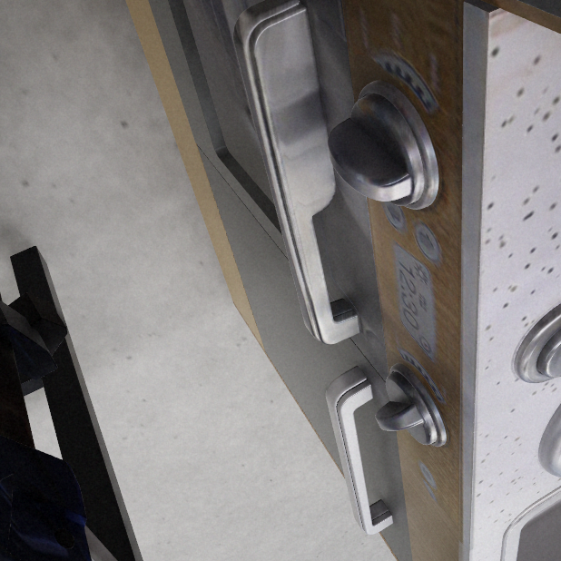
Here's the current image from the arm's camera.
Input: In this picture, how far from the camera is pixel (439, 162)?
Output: 0.245 metres from the camera.
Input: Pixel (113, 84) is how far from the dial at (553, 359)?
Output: I'd say 0.625 metres.
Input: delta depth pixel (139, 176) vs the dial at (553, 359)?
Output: Around 0.556 metres deeper.
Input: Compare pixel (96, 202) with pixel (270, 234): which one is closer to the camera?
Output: Closer: pixel (270, 234)
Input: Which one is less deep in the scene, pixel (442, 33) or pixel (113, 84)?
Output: Going with pixel (442, 33).
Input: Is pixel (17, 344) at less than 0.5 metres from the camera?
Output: yes
